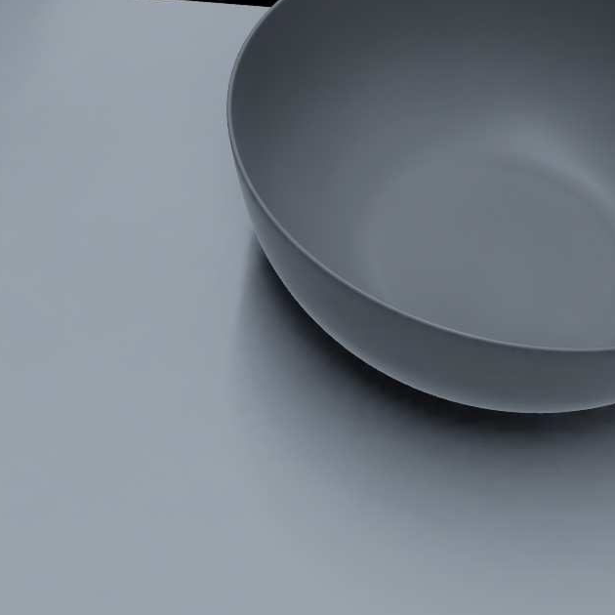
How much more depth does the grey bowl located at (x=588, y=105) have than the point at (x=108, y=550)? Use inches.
About 3.3 in.
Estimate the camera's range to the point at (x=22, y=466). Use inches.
About 13.5 in.
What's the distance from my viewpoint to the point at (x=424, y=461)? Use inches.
About 13.6 in.
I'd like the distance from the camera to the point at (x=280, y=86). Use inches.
About 14.9 in.
